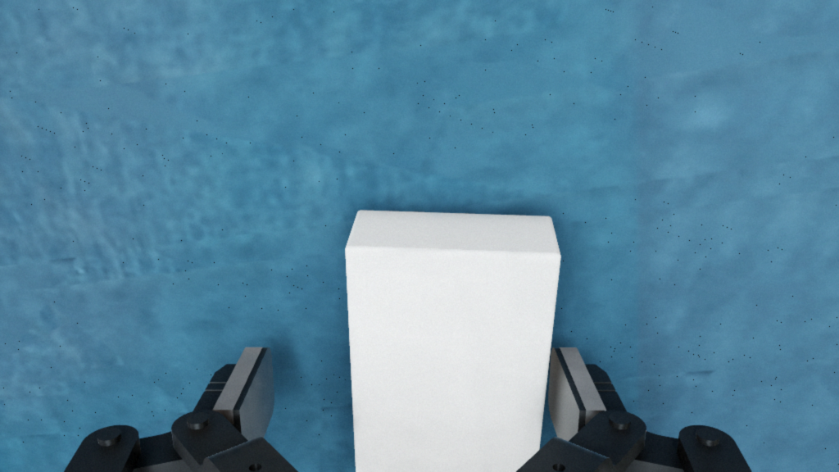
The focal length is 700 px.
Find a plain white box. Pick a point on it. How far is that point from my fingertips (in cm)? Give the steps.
Where the fingertips would meet: pixel (411, 367), depth ≈ 21.4 cm
Plain white box: pixel (421, 383), depth ≈ 20.0 cm
Ahead = object depth - fingertip depth = 20.0 - 21.4 = -1.4 cm
Right of the fingertips ≈ 0.3 cm
Down from the fingertips ≈ 0.2 cm
Distance = sqrt(ahead^2 + right^2 + down^2) = sqrt((-1.4)^2 + 0.3^2 + 0.2^2) = 1.4 cm
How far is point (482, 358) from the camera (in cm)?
19.5
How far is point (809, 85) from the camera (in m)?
0.179
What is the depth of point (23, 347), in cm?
23.4
